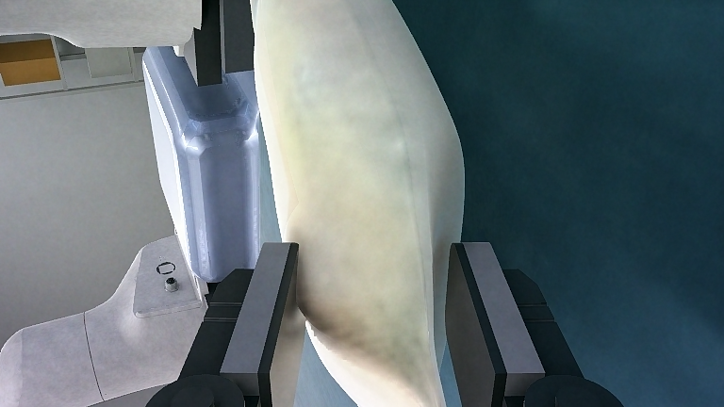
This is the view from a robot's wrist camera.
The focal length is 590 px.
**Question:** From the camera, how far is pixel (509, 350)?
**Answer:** 81 mm.

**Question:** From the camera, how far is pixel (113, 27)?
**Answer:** 401 mm.

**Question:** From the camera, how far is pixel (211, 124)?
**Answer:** 544 mm.

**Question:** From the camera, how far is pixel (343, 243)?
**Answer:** 99 mm.

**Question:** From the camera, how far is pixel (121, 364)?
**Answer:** 680 mm.

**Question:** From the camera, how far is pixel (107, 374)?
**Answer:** 676 mm.

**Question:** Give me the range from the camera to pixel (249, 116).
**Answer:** 555 mm.

